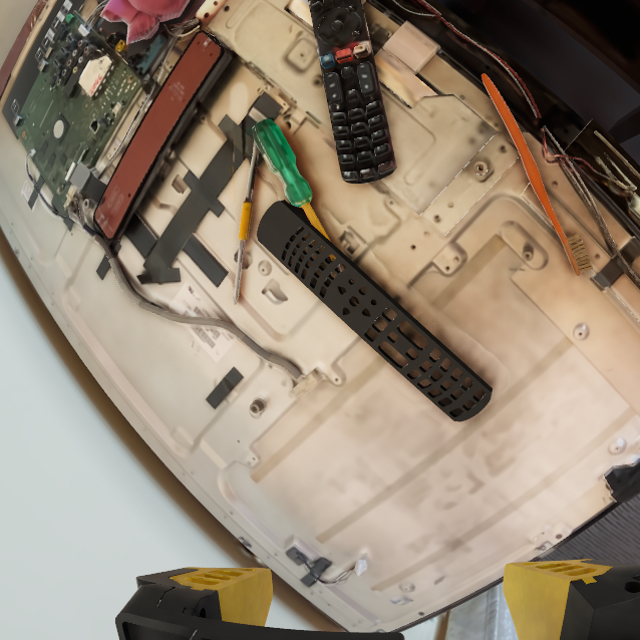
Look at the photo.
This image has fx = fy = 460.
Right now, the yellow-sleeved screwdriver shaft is 34.4cm from the gripper tips.
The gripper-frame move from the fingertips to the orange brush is 15.3cm right, 17.2cm up and 15.9cm forward.
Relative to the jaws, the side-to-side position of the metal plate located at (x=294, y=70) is 7.8cm left.
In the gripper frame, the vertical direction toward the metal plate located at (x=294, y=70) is up.
